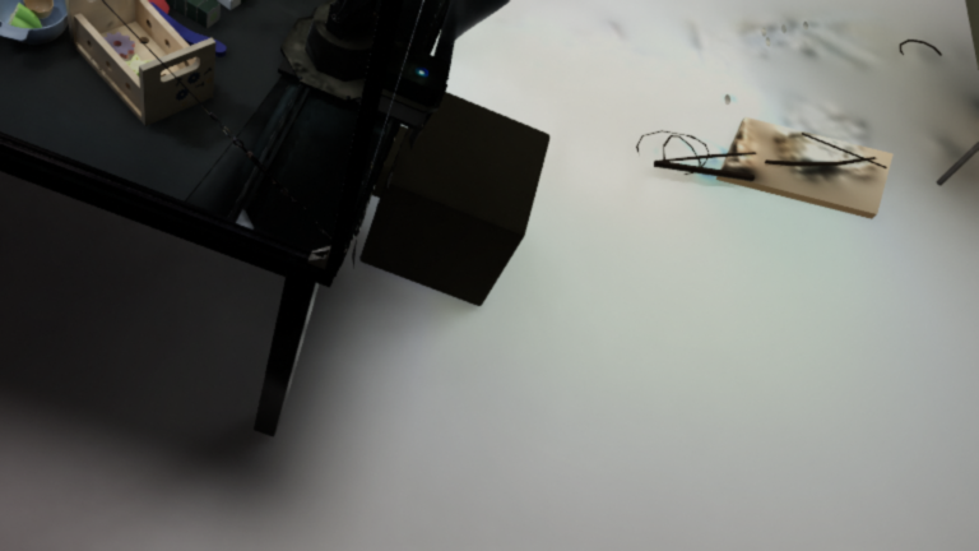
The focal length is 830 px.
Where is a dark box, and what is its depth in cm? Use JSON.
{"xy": [479, 195], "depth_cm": 200.7}
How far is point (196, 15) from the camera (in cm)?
147.1
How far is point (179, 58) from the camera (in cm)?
127.2
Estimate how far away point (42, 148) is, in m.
1.239
